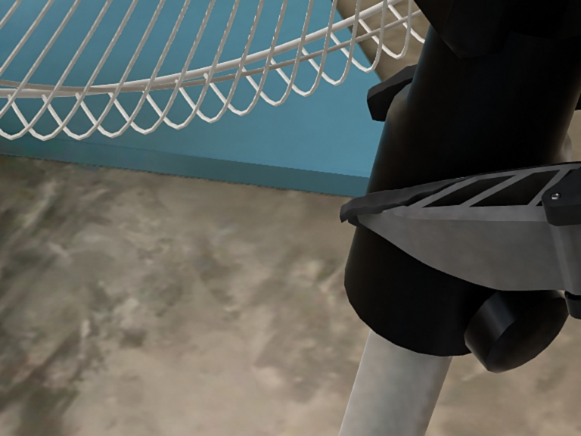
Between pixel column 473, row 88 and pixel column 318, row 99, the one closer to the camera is pixel column 473, row 88.
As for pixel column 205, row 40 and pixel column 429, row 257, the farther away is pixel column 205, row 40.
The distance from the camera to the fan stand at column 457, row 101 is 0.411 m.
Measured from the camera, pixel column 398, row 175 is 0.434 m away.
